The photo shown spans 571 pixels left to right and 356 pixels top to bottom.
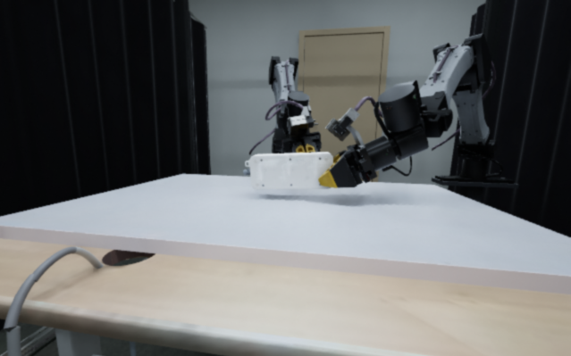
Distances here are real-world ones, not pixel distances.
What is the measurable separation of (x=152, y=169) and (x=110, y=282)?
177.0 cm

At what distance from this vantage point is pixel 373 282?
237 mm

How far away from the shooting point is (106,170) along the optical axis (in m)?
1.41

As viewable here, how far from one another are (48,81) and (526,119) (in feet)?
8.85

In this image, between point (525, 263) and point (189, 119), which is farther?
point (189, 119)

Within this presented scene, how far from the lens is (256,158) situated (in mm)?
471

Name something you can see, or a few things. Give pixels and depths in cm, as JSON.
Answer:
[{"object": "white power strip", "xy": [265, 177], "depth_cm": 47.8}]

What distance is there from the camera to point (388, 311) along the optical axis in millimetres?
196

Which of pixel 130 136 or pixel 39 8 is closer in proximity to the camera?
pixel 39 8

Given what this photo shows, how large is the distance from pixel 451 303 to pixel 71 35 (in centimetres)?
177.7

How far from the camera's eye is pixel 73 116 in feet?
4.02

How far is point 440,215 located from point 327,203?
7.45 inches

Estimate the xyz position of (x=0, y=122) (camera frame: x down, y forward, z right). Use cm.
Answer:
(-21.4, 91.0, -109.8)

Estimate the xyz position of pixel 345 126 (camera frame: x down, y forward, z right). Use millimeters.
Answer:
(-93, 425, 108)

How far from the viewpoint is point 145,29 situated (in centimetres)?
165.3

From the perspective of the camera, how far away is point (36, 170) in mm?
1065

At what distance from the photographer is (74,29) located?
3.929 ft

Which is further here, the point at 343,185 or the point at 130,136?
the point at 130,136
